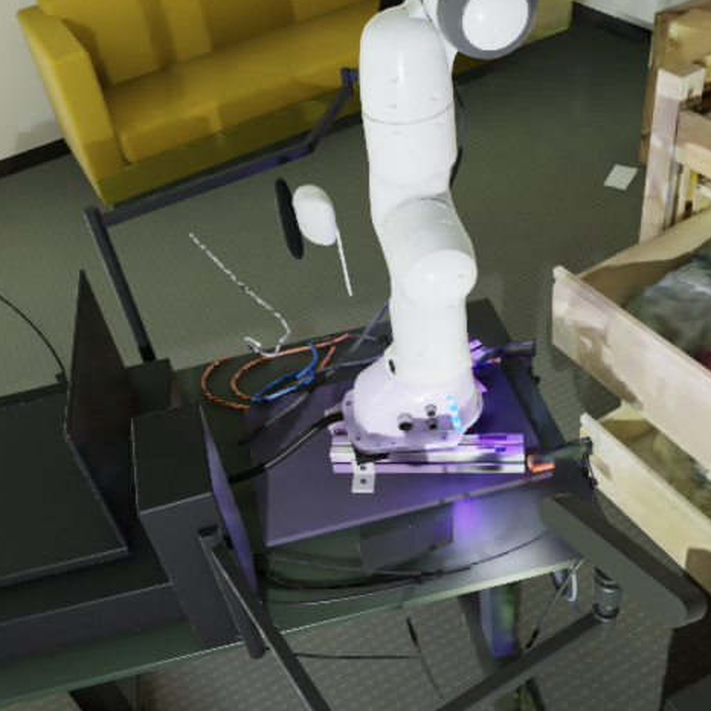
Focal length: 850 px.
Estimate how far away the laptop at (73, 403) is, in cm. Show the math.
Real size: about 41.9 cm
Endpoints: (40, 576), (94, 296)
Apparent size = sqrt((94 - 40)^2 + (576 - 296)^2) = 285 px
Depth = focal length * real size / apparent size = 850 * 41.9 / 285 = 125.0 cm
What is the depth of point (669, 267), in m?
1.858
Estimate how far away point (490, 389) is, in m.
1.452
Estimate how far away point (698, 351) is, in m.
1.683
